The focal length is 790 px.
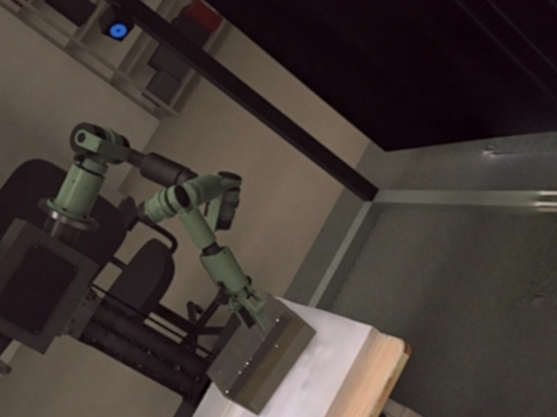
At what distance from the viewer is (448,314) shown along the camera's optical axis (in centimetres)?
245.0

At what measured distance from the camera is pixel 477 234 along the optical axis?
8.395 ft

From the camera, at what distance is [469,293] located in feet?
7.972

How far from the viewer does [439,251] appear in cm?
266.3

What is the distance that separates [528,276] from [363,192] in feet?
2.914

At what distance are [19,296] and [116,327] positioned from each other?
46.8cm

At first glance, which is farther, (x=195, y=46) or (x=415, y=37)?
(x=195, y=46)

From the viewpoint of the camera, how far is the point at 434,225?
108.84 inches

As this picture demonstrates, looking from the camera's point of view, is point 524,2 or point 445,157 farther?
point 445,157

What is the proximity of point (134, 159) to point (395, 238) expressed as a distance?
1178 millimetres

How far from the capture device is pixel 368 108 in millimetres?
2839

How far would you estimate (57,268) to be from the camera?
2032 millimetres

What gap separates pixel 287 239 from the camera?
140.46 inches

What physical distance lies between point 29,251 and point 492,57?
135.3cm

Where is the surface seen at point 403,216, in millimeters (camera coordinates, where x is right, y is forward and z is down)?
(467, 2947, 31)

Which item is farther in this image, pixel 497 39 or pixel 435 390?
pixel 435 390

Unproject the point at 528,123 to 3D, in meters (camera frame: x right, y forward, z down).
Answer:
(0.765, 2.419, -0.262)
